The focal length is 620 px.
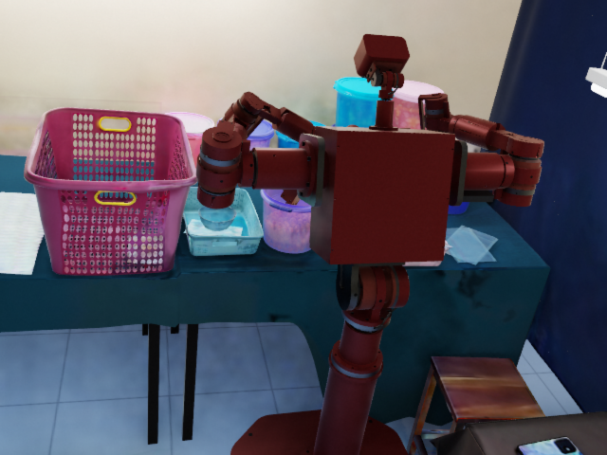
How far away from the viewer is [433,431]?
7.271 ft

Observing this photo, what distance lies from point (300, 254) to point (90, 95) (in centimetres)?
104.1

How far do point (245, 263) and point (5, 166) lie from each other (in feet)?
3.313

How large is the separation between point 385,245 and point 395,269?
0.368 feet

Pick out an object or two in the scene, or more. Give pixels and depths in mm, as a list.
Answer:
- large magenta basket [172,127]: 2040 mm
- loose clear bag [465,246]: 2094 mm

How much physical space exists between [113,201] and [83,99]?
48.0 centimetres

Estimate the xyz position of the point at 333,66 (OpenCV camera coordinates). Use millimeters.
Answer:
(120, -644, 2486)

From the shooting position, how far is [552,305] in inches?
81.20

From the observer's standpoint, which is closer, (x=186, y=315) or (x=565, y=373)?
(x=186, y=315)

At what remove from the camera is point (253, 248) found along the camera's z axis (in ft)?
6.149

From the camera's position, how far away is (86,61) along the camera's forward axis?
88.29 inches

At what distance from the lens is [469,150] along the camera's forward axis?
9.341ft

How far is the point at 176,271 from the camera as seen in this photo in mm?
1784

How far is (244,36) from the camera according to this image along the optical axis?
233.8 centimetres

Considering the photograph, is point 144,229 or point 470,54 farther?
point 470,54

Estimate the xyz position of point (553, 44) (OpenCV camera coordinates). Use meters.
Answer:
(0.857, -0.629, 2.128)

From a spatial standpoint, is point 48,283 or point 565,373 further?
point 565,373

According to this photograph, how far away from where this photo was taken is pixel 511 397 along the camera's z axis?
193.9cm
